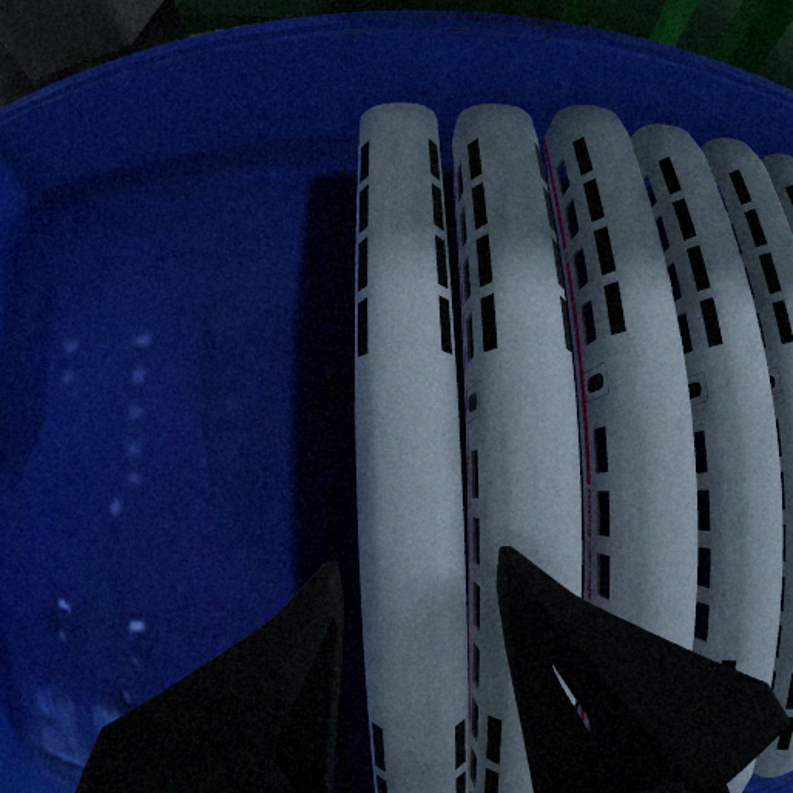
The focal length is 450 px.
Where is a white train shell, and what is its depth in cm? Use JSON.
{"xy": [411, 619], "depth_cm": 11.4}
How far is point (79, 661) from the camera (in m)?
0.138
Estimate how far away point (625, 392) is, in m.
0.134
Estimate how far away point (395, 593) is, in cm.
11.6
